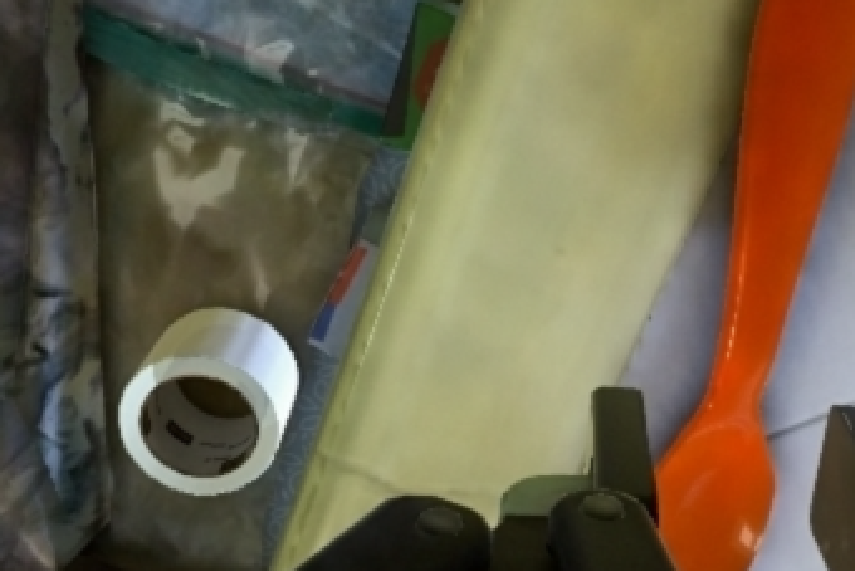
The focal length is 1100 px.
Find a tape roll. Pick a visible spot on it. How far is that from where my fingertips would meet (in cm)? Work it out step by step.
Where the fingertips would meet: at (723, 451), depth ≈ 17.3 cm
Tape roll: at (157, 438), depth ≈ 41.5 cm
Forward = object depth - fingertip depth = 41.5 - 17.3 = 24.2 cm
Right of the fingertips ≈ -17.9 cm
Down from the fingertips ≈ 1.3 cm
Distance = sqrt(forward^2 + right^2 + down^2) = sqrt(24.2^2 + (-17.9)^2 + 1.3^2) = 30.1 cm
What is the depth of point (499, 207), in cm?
22.2
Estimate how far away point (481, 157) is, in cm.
21.6
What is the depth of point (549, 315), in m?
0.237
